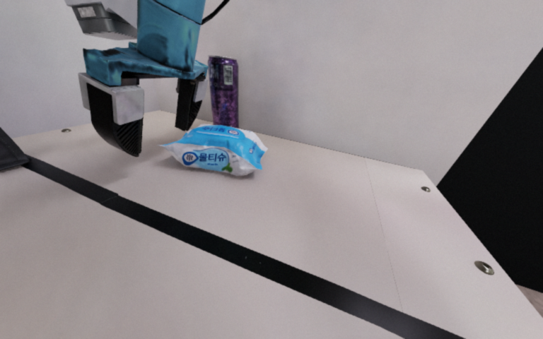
<question>What's the length of the vector from the purple drink can seen at x=223, y=88 to the point at x=319, y=214 in centimetres?</question>
<answer>27.6 centimetres</answer>
<question>The point at x=319, y=214 and the purple drink can seen at x=223, y=88: which one is nearer to the camera?</question>
<answer>the point at x=319, y=214</answer>
<question>What depth would a depth sensor at the camera report for the point at x=167, y=258 in centimetres?</question>
<answer>14.5 centimetres</answer>
<question>For the log: distance between the point at x=158, y=88 and the point at x=411, y=320 in centimetres?</question>
<answer>66.9 centimetres</answer>
<question>What depth does the camera see the point at x=125, y=306 at in centimetres?</question>
<answer>11.5 centimetres</answer>
